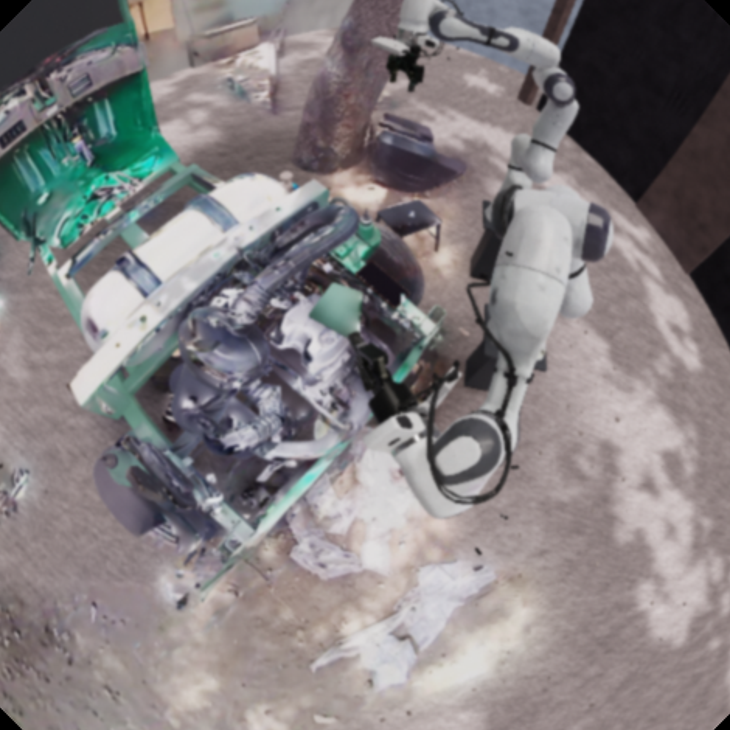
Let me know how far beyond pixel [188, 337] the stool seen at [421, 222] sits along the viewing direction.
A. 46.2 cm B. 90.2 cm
B.
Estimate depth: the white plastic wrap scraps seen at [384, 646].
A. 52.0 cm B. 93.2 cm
B.
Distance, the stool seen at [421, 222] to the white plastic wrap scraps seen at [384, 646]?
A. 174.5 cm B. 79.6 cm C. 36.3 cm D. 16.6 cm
A.
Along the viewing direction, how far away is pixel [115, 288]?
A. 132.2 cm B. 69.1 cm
B.
